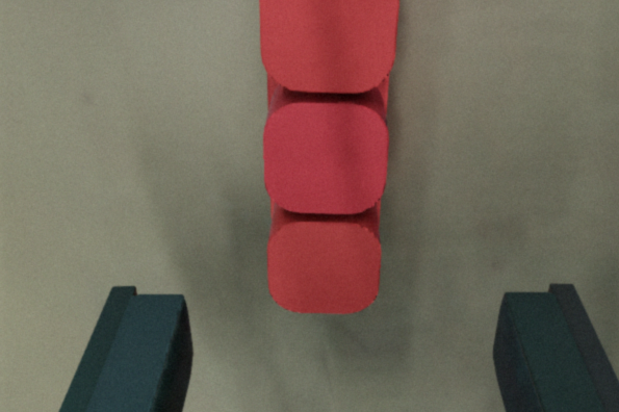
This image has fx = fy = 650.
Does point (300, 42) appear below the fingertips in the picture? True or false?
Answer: False.
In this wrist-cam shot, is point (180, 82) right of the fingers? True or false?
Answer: False.
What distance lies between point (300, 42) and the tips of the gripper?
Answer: The fingertips are 5.8 cm from point (300, 42).
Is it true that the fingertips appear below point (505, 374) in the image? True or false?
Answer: False.
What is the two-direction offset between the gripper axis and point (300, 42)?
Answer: Move the gripper 0.9 cm left and 5.4 cm up.
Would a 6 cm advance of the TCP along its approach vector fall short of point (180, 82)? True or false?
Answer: True.
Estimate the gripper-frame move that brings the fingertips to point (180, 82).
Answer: Measured from the fingertips in the gripper's frame, point (180, 82) lies 5.1 cm left, 2.1 cm up and 7.5 cm forward.
